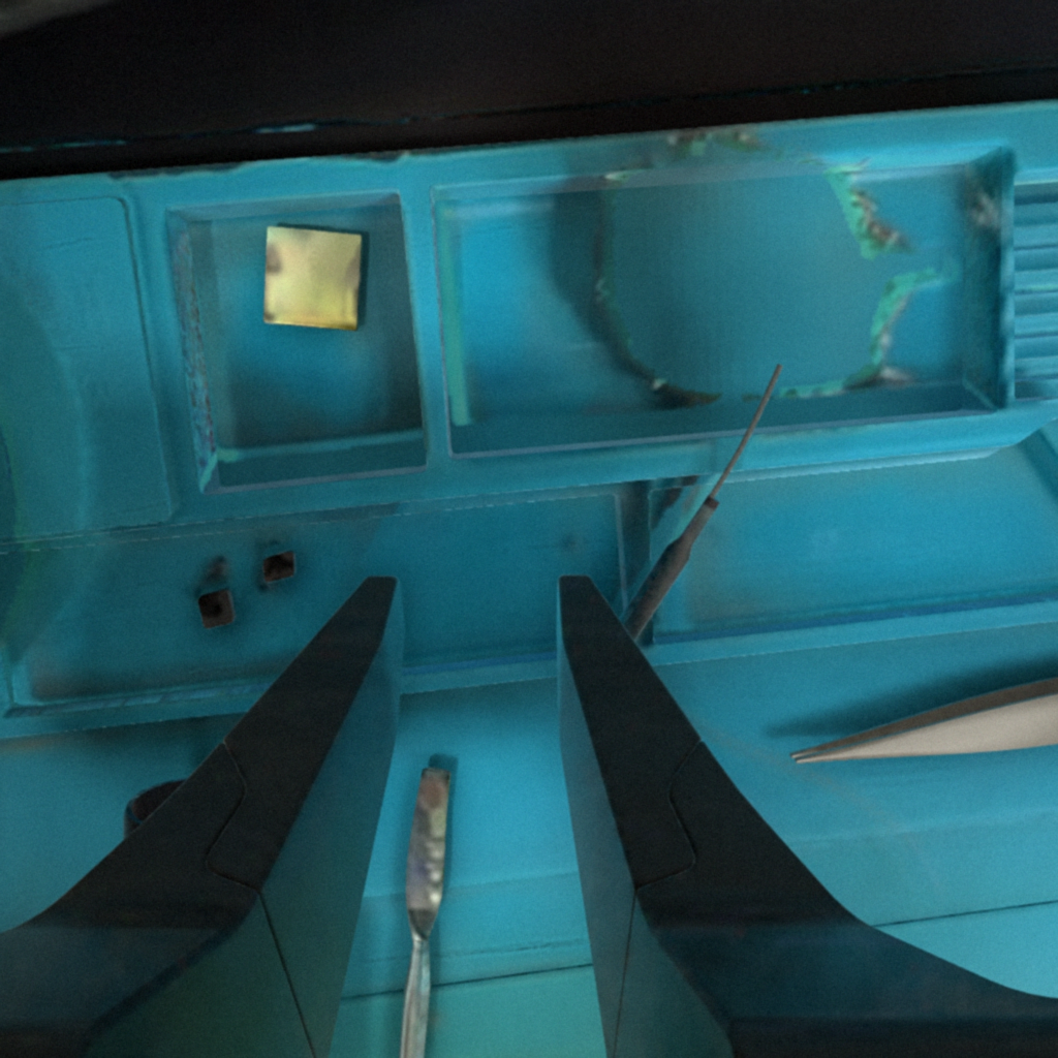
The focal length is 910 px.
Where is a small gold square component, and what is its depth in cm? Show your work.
Position in the image: (321, 288)
Opposite edges: (309, 327), (315, 230)
Size in pixels = √((315 − 309)² + (327 − 230)²) = 97 px
Physical size ≈ 1.5 cm
Distance = focal length × physical size ÷ size in pixels = 910 × 1.5 ÷ 97 = 14.1 cm
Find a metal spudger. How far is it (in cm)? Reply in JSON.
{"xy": [434, 798], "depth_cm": 15.4}
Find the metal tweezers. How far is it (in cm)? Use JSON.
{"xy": [961, 729], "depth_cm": 15.4}
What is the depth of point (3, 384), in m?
0.132
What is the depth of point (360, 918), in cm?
16.1
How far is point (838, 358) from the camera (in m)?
0.152
